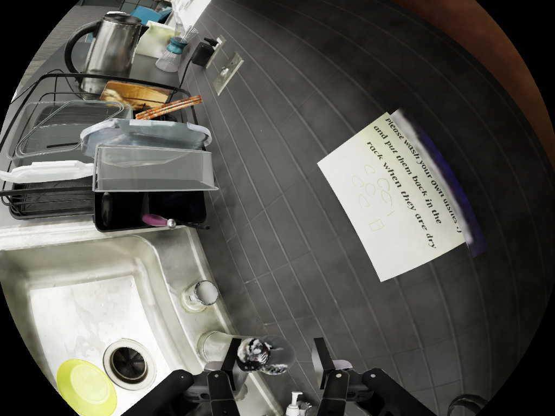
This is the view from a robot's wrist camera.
<question>Depth estimate for the kettle @ [117, 51], please. Use metres.</question>
<answer>0.257 m</answer>
<question>Depth to point [361, 117], please. Use metres.</question>
<answer>0.216 m</answer>
<question>Find the real distance, not the image one, between the glass coffee jug @ [173, 53] and the kettle @ [117, 51]. Use metres.</question>
<answer>0.390 m</answer>
<question>What is the distance between point [111, 204] and point [361, 57], measured point to point? Use metres.</question>
<answer>0.365 m</answer>
<question>Does the glass coffee jug @ [173, 53] appear deeper in the image than the clear grey box @ [138, 161]?</question>
<answer>Yes</answer>
<question>What's the z-distance of point [198, 25] from the camera? Use metres.</question>
<answer>0.556 m</answer>
<question>For this photo, is point [111, 204] or point [361, 57] closer to the camera?</question>
<answer>Point [111, 204]</answer>
<question>Depth estimate for point [201, 105], please. Use metres.</question>
<answer>0.480 m</answer>
